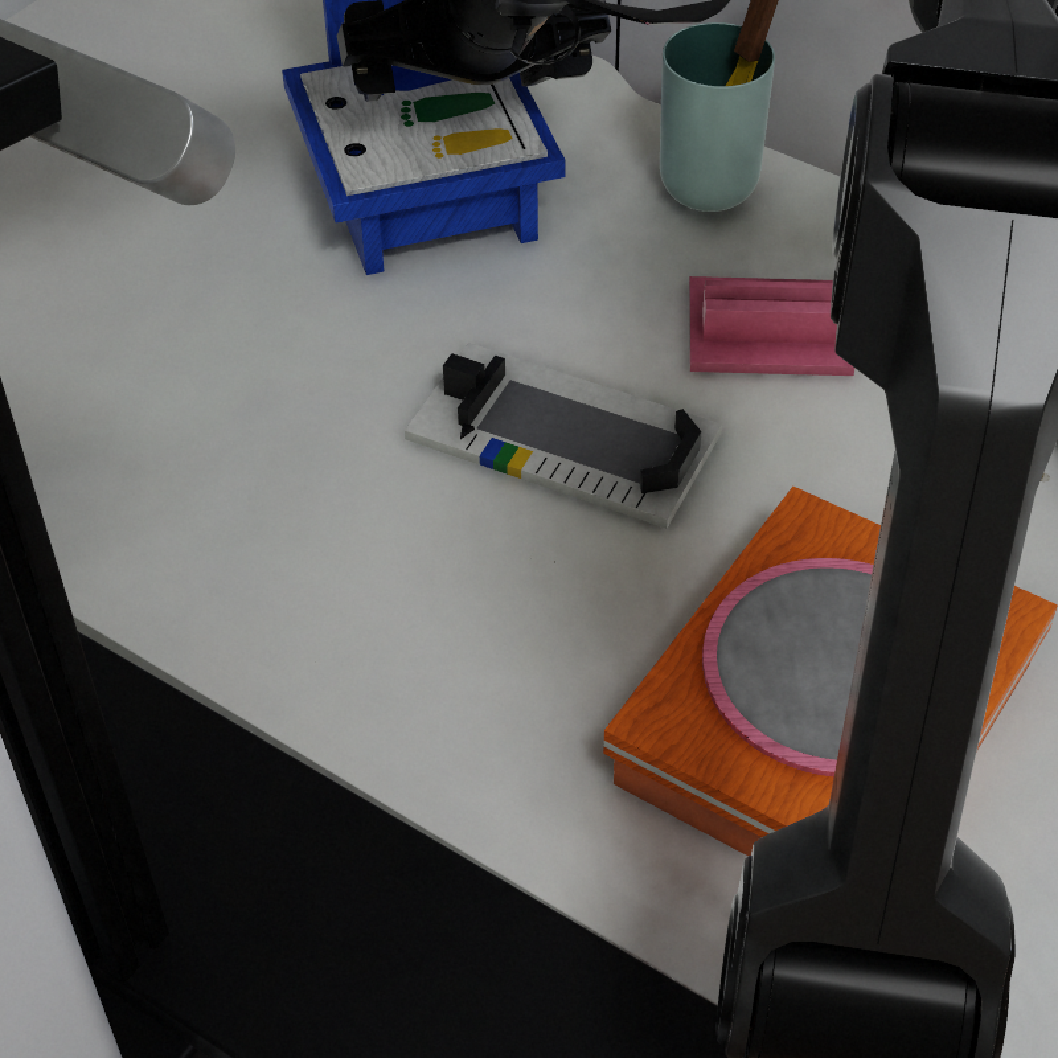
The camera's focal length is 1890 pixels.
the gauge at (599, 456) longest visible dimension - 0.169m
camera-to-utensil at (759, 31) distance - 1.190m
